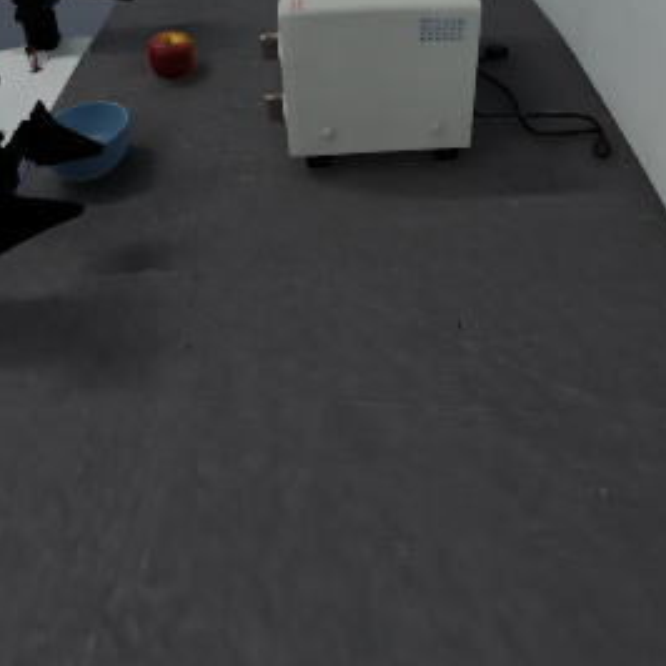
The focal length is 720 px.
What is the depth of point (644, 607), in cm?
45.5
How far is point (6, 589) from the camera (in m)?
0.428
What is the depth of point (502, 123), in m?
0.886
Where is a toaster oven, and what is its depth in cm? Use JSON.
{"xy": [361, 21], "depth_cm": 66.6}
